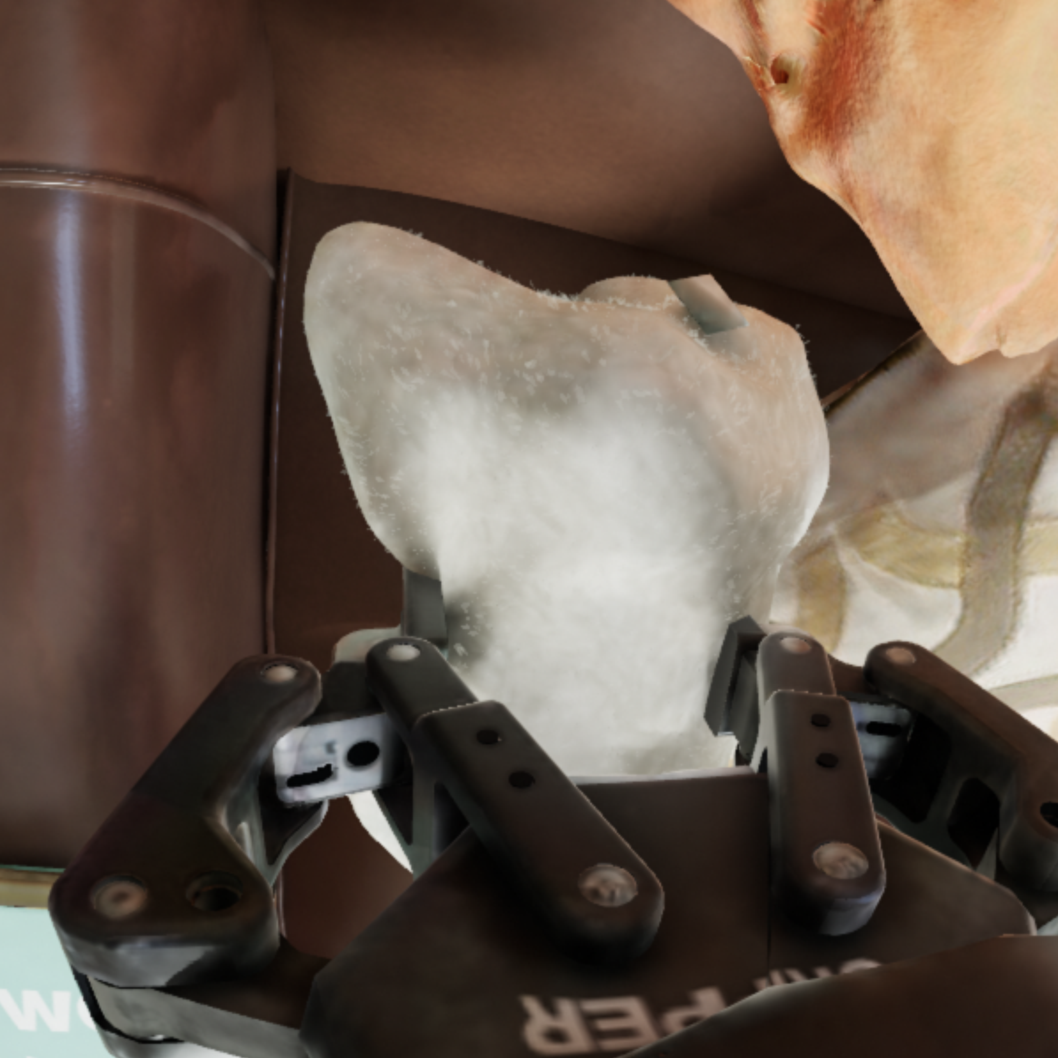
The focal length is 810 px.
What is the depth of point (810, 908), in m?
0.068
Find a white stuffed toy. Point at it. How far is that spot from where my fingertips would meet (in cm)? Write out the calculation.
Where the fingertips would meet: pixel (552, 595), depth ≈ 17.2 cm
White stuffed toy: pixel (653, 500), depth ≈ 12.4 cm
Ahead = object depth − fingertip depth = 12.4 − 17.2 = -4.8 cm
Right of the fingertips ≈ 0.8 cm
Down from the fingertips ≈ -1.9 cm
Straight-line distance = √(ahead² + right² + down²) = √((-4.8)² + 0.8² + (-1.9)²) = 5.2 cm
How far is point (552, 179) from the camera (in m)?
0.327
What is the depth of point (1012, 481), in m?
0.195
